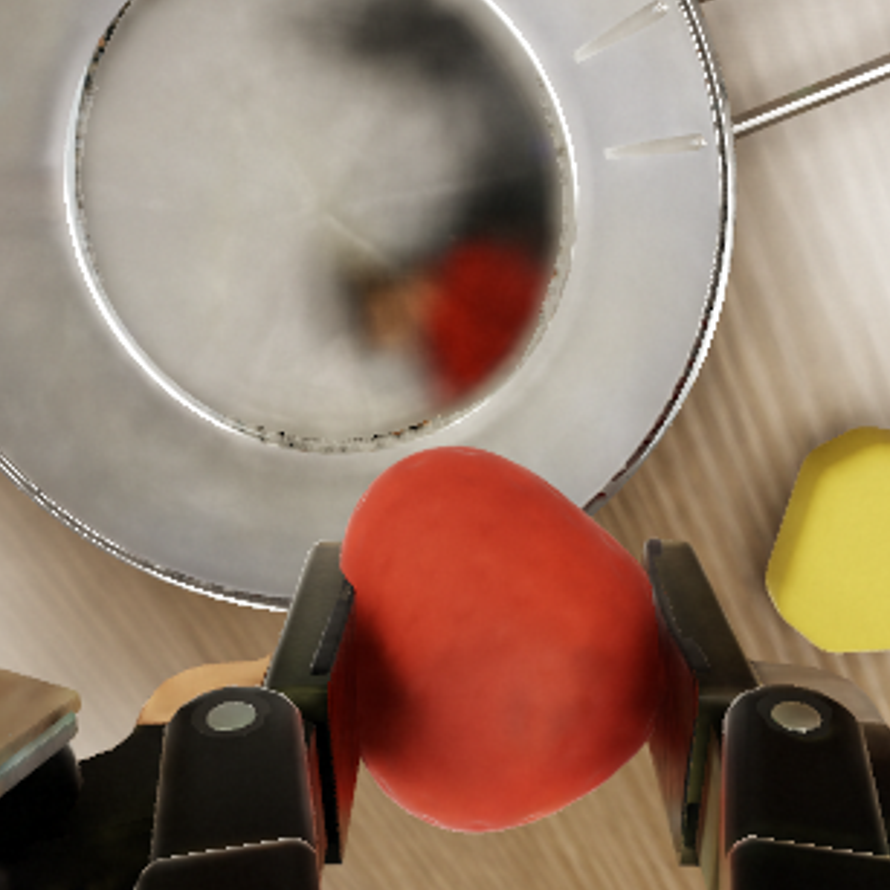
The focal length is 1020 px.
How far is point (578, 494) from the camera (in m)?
0.18
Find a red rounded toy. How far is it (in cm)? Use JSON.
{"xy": [450, 589], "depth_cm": 10.9}
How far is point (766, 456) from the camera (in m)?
0.20
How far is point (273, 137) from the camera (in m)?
0.18
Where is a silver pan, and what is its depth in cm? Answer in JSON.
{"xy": [184, 207], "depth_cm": 18.2}
